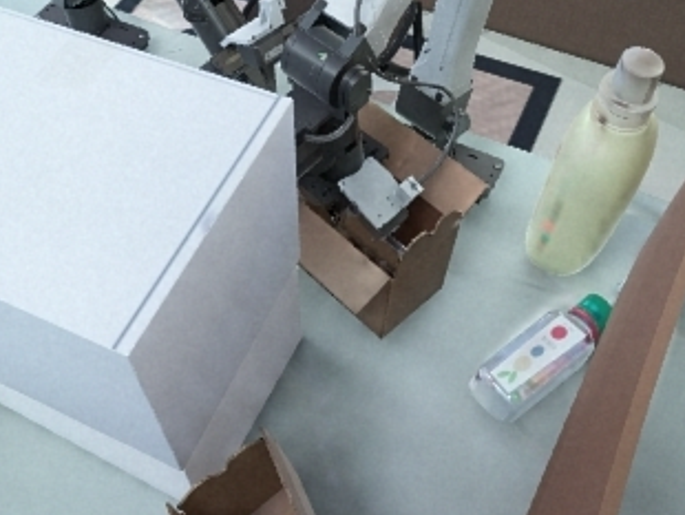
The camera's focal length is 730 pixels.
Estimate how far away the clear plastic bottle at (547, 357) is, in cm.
78.6
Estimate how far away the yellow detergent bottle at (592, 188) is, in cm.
79.8
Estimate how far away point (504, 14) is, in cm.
185.9
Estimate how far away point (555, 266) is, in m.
0.919
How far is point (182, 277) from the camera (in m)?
0.460
